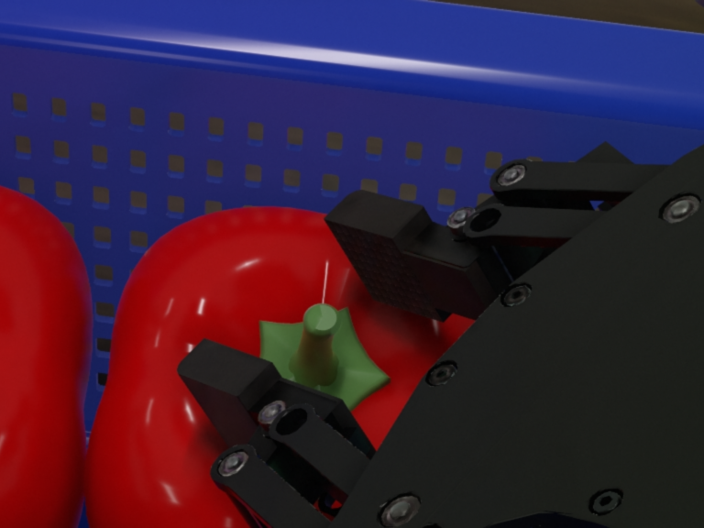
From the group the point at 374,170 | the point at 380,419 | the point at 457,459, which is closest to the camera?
the point at 457,459

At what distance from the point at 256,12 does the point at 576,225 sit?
0.09m

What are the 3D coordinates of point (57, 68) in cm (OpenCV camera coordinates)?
(-5.0, -3.3, 42.8)

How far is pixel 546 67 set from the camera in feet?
1.38

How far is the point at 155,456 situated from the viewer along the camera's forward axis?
15.87 inches

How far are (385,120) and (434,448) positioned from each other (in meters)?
0.11

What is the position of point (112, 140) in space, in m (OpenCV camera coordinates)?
(-0.042, -0.022, 0.439)

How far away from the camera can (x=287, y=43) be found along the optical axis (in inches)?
16.65

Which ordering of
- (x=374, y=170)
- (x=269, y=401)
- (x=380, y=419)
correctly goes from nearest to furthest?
1. (x=269, y=401)
2. (x=380, y=419)
3. (x=374, y=170)

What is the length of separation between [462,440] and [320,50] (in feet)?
0.36

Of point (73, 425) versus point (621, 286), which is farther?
point (73, 425)

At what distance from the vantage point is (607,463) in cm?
31.4

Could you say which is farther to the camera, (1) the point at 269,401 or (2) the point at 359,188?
(2) the point at 359,188

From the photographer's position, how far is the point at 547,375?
1.094 feet

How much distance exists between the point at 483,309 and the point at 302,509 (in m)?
0.05

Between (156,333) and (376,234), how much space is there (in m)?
0.05

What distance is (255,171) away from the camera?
0.54m

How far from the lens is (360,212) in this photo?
394mm

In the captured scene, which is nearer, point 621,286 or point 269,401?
point 621,286

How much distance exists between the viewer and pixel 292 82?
0.42 m

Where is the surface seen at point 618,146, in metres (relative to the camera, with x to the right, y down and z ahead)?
(0.045, -0.020, 0.425)

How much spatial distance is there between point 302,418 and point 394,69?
0.270ft

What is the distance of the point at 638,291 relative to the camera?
338 mm
